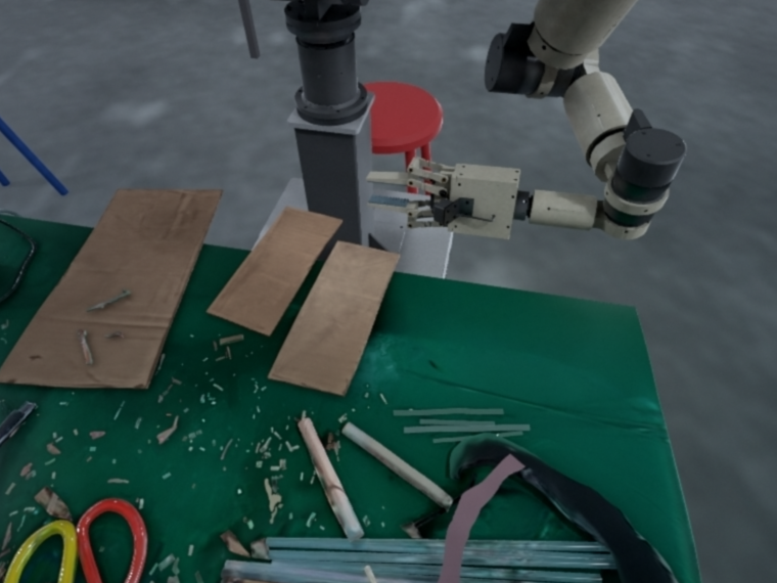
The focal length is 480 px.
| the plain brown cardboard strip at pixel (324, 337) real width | 3.7 inches |
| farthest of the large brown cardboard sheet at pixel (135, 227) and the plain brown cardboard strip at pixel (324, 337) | The large brown cardboard sheet |
